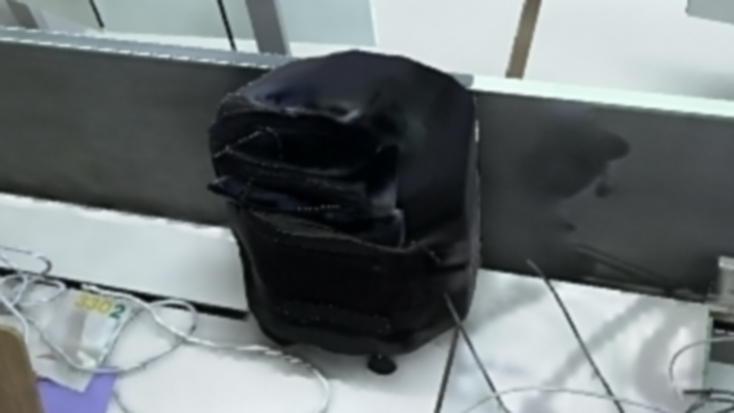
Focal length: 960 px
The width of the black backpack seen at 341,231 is 0.39 m.
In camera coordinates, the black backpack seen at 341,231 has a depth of 1.20 m.
